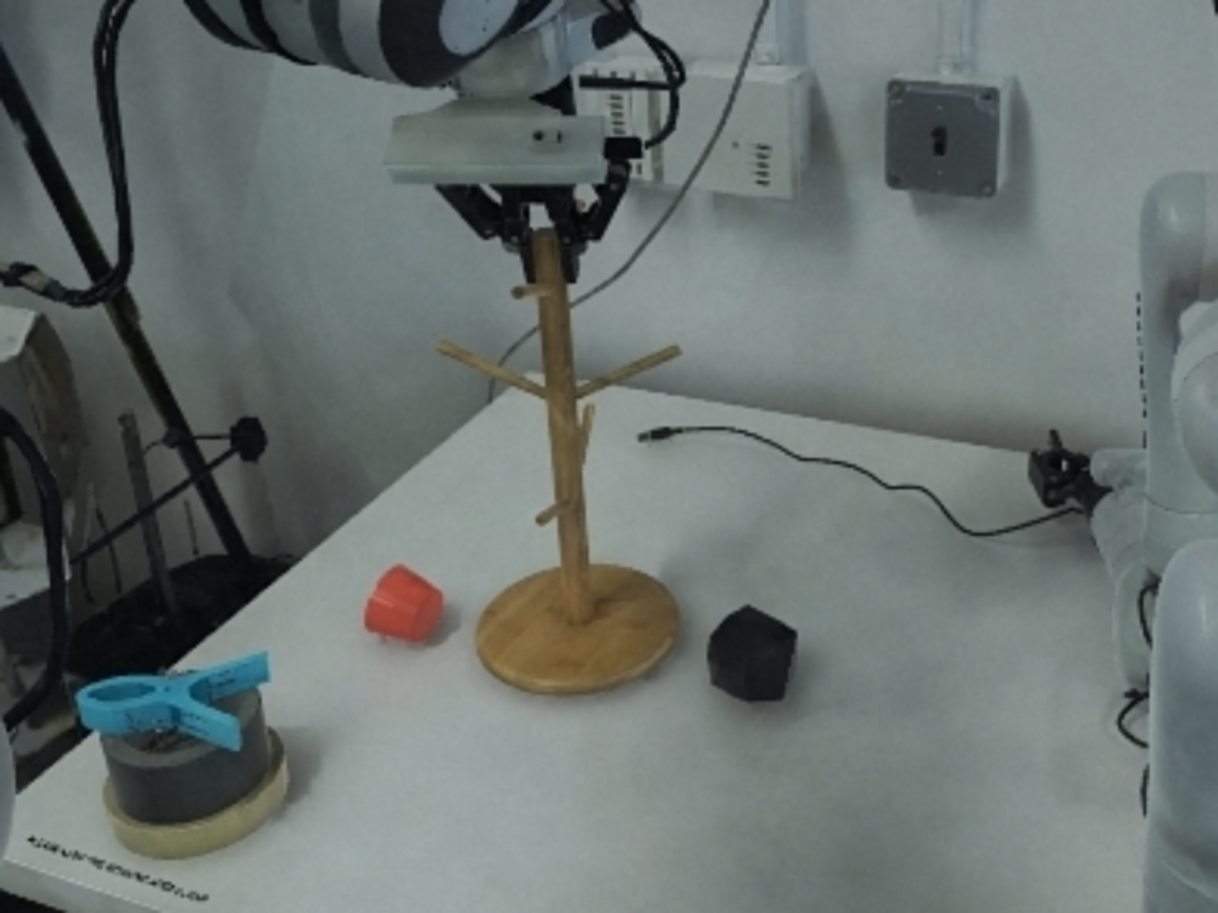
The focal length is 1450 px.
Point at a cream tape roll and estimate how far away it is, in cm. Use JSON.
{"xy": [129, 830], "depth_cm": 95.9}
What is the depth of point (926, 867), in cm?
94.9
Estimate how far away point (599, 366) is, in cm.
160.1
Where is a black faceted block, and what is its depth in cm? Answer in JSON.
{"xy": [746, 652], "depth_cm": 107.5}
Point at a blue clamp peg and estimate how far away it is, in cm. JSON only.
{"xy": [129, 693], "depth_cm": 99.4}
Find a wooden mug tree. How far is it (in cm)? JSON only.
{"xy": [556, 627], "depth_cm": 116.5}
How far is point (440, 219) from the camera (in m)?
1.595
